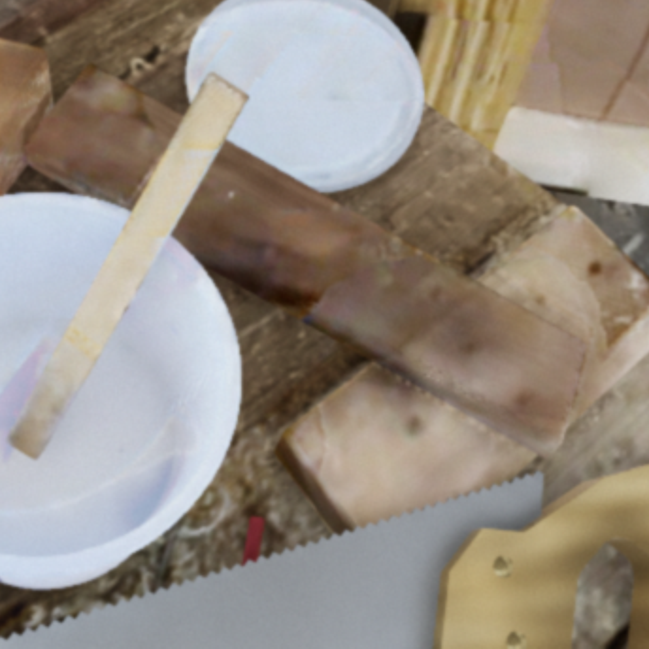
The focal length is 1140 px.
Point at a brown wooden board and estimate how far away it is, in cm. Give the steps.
Position in the image: (280, 229)
Endpoints: (358, 352), (417, 247)
Size in the image = sqrt((417 - 358)**2 + (352 - 247)**2) = 120 px
Physical size ~ 4.8 cm
Depth = focal length * physical size / size in the image = 1140 * 4.8 / 120 = 45.6 cm
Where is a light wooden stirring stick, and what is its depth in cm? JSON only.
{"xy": [82, 351], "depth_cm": 39.1}
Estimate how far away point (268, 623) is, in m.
0.407
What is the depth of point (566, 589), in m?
0.422
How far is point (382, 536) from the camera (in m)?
0.423
